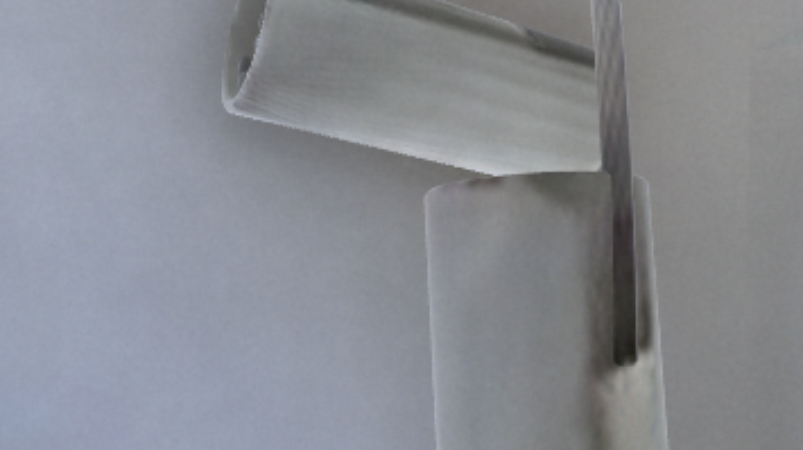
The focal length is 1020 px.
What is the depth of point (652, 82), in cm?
16.3
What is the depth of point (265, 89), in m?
0.116
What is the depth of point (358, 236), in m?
0.139
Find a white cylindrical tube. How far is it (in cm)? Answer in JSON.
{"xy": [516, 390], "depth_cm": 8.2}
